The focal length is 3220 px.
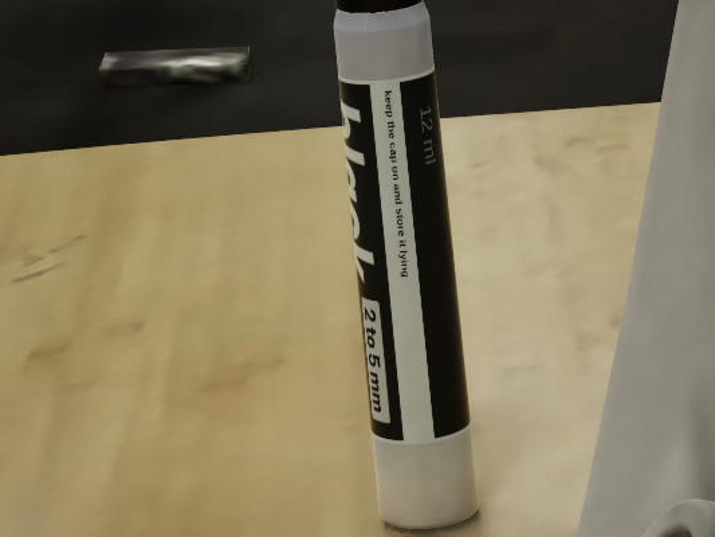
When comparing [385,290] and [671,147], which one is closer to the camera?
[671,147]

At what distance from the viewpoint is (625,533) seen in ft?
0.784

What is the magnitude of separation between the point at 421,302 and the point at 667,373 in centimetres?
31.3

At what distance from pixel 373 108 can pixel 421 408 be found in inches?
2.13

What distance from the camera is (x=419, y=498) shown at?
1.856 ft

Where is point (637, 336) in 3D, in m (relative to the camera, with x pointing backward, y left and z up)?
(-0.252, -0.022, -0.005)

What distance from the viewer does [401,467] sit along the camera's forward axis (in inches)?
22.25

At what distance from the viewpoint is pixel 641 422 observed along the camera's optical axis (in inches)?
9.63

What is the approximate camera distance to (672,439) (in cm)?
23.8

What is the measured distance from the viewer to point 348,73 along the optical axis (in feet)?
1.800

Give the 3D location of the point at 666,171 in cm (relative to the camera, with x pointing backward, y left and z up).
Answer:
(-25.8, -2.5, 0.8)

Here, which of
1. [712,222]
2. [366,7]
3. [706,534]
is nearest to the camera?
[706,534]

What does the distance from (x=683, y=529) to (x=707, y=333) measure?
2.0 cm

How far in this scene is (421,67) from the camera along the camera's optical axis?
548mm

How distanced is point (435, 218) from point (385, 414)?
0.036 metres

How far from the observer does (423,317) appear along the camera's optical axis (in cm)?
55.7

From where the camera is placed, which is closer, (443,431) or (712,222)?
(712,222)
